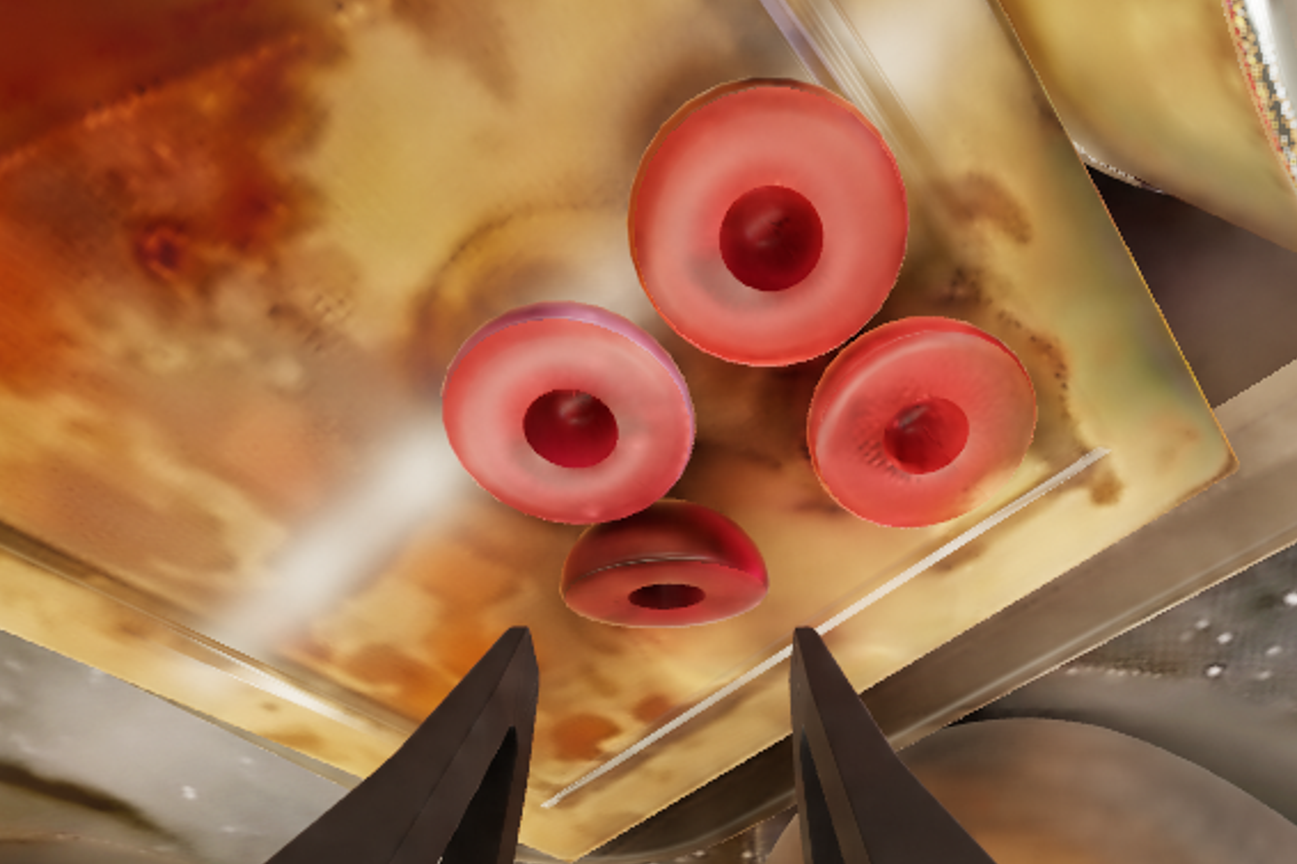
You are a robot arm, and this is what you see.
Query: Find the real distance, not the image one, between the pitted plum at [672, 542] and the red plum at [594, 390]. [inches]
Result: 1.0
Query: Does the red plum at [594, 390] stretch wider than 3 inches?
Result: no
